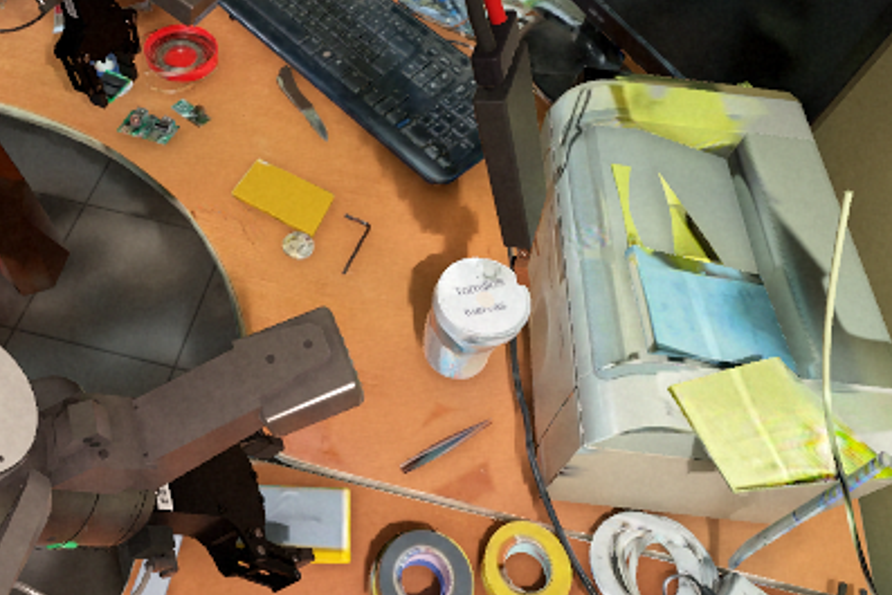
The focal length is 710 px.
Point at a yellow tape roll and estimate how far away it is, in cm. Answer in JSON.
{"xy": [560, 578], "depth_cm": 53.0}
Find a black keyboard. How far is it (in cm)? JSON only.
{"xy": [410, 93], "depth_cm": 82.2}
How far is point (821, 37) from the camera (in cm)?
61.5
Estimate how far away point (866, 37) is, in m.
0.580
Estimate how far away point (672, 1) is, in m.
0.735
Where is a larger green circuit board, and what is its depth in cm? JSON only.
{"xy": [158, 131], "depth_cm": 77.7}
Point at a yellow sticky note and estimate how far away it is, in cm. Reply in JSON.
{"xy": [758, 436], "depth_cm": 45.3}
